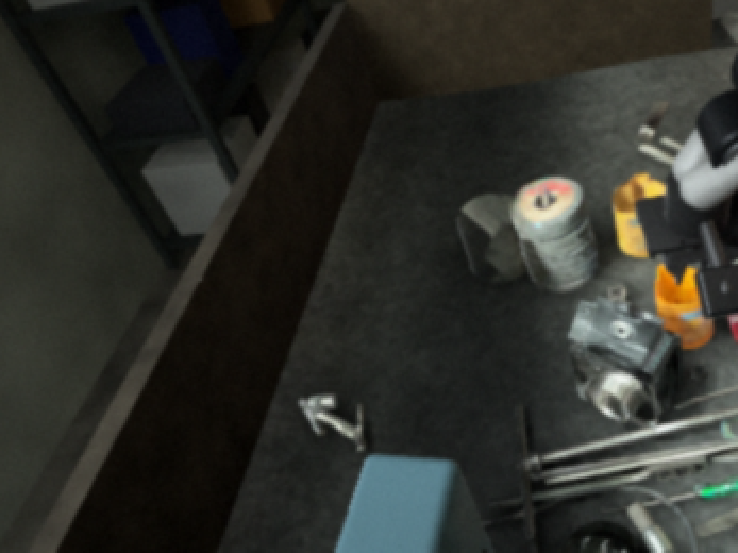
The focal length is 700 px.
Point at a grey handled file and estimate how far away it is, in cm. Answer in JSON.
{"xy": [715, 526], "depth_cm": 64.8}
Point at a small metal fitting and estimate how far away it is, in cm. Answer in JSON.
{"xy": [326, 400], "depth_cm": 84.7}
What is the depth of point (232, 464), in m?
0.790
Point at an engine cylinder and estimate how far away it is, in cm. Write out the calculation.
Position in the image: (615, 369)
Edge pixels: (605, 416), (642, 310)
Apparent span = √((642 - 605)² + (416 - 310)²) = 112 px
Real span ≈ 12.3 cm
Distance = focal length × real span / apparent span = 700 × 12.3 / 112 = 76.9 cm
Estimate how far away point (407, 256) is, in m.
1.049
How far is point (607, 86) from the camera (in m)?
1.268
